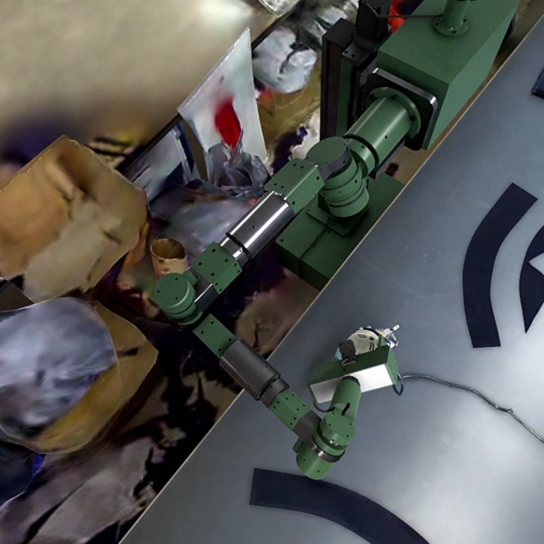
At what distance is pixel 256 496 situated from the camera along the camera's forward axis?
106.1 centimetres

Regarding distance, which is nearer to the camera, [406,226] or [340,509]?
[340,509]

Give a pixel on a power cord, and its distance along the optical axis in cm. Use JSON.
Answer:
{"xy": [452, 384], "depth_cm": 112.2}

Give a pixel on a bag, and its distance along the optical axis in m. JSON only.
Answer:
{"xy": [54, 375], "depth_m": 1.402}

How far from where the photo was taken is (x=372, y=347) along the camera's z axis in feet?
3.219

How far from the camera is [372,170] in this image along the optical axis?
1.011m

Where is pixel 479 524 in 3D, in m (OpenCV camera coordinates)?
(0.435, 0.530, 1.011)

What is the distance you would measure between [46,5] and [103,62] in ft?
1.426

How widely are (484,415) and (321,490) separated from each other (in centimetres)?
40.7

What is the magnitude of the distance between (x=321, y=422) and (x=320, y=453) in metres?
0.044

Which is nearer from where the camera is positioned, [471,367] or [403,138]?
[403,138]

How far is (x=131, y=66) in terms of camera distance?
1.737 meters

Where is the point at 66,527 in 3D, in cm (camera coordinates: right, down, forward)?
(-73.9, 92.0, 173.5)

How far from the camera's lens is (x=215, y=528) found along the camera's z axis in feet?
3.429

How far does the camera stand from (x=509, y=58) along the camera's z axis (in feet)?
4.967

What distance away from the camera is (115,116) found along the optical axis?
164.7cm

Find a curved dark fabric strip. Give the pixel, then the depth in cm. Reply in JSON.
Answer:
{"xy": [474, 269], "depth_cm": 123.6}

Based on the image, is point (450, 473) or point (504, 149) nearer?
point (450, 473)

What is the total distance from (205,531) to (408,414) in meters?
0.520

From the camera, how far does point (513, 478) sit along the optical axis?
3.413 feet
